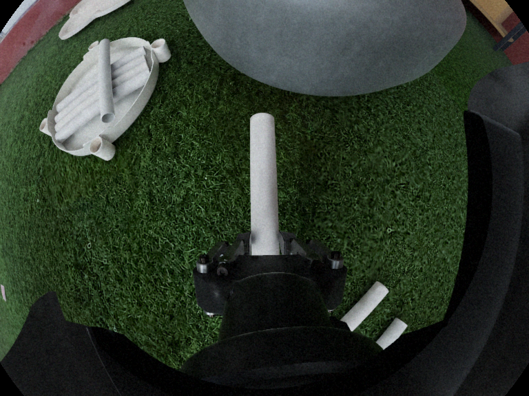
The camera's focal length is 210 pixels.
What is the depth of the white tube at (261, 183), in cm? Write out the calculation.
Real size: about 2.8 cm
Edge pixels: (250, 184), (276, 183)
Size in the image = sqrt((276 - 250)^2 + (184 - 183)^2) = 26 px
Distance = focal length * real size / size in the image = 210 * 2.8 / 26 = 22.6 cm
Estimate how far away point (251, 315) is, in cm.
6.4
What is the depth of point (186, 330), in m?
0.300
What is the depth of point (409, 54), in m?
0.197
